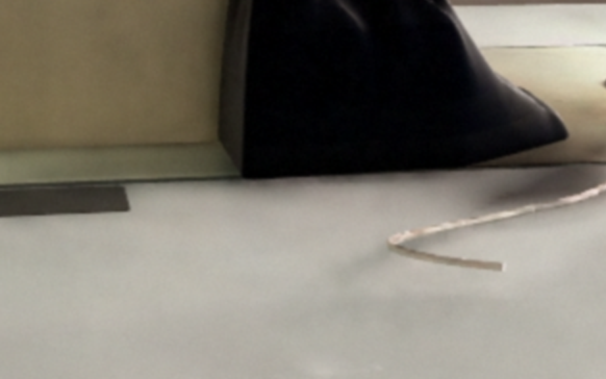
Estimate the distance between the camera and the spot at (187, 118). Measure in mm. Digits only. 749
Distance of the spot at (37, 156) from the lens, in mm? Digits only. 731
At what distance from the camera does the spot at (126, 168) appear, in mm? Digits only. 720
